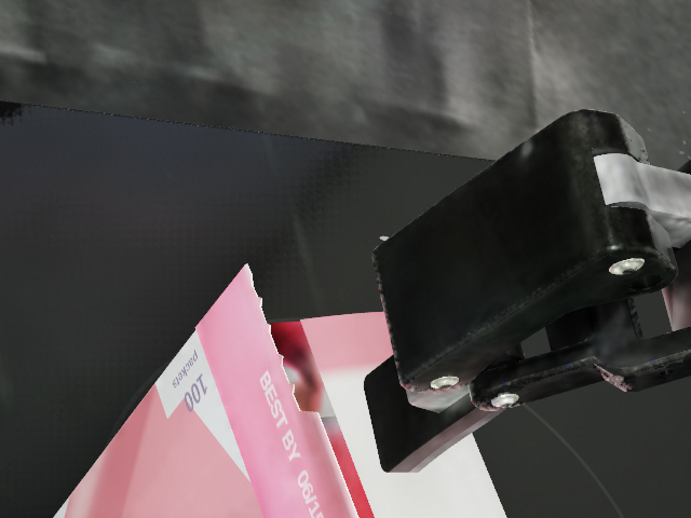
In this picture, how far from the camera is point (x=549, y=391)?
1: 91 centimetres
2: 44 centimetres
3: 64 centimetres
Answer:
2
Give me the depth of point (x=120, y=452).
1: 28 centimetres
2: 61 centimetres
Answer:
2
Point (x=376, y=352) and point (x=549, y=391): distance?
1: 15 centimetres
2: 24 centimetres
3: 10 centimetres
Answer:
1
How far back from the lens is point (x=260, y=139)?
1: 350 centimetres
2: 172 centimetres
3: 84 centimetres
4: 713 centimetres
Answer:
3
